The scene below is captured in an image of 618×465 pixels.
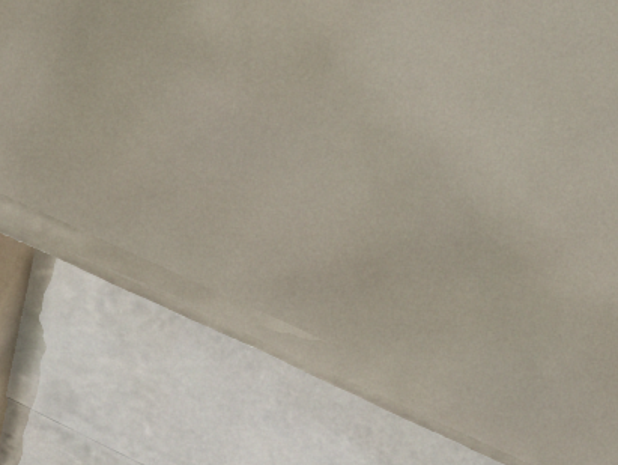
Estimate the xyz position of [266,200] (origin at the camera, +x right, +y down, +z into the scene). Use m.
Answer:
(-0.008, -0.006, 0.142)

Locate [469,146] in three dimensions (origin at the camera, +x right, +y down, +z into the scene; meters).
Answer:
(0.031, -0.017, 0.144)

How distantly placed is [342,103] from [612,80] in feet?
0.177

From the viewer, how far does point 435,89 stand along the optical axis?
14.8 cm

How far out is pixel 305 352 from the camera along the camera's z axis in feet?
0.437

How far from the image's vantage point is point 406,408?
0.425ft

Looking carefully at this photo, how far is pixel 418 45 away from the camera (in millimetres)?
151

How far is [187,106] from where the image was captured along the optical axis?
14.9cm

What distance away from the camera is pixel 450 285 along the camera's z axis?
136 mm

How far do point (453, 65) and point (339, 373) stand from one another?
0.066m

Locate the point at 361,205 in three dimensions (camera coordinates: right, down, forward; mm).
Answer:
(10, -5, 141)

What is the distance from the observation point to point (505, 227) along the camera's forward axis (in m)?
0.139

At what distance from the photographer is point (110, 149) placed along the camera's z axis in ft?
0.482

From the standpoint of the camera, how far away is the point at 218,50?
0.153m

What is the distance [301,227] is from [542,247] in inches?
1.79

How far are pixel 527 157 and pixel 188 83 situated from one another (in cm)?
6.9

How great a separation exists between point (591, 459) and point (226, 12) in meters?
0.112

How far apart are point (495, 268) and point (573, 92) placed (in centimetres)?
4.0
